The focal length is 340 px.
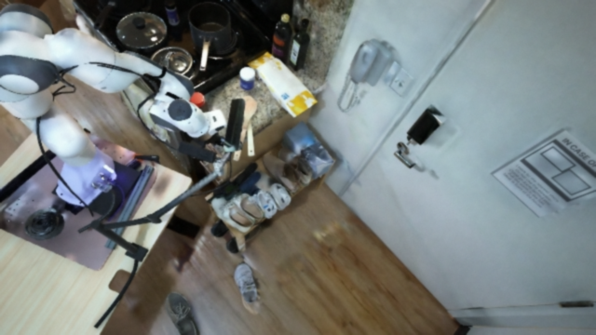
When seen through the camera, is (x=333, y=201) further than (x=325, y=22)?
Yes

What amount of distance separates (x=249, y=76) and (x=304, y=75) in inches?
11.39

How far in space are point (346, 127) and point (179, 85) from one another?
2.995 feet

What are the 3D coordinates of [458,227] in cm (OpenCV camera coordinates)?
(72.0, 26.9, 154.0)

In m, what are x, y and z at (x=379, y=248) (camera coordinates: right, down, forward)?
(0.525, 0.525, 2.215)

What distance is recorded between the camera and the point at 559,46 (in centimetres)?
83.5

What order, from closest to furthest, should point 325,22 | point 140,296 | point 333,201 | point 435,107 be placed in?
point 435,107, point 325,22, point 140,296, point 333,201

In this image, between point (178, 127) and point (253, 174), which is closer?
point (178, 127)

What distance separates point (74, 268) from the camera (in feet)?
4.060

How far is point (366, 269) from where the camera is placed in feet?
7.049

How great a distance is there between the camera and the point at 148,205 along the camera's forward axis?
53.98 inches

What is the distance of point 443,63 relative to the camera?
110.5cm

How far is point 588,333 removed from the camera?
4.257 feet

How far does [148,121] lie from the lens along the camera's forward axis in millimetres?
1576

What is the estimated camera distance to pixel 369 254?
2190 millimetres

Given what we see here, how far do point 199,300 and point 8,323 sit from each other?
0.930 m

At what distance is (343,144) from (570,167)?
1.046 meters
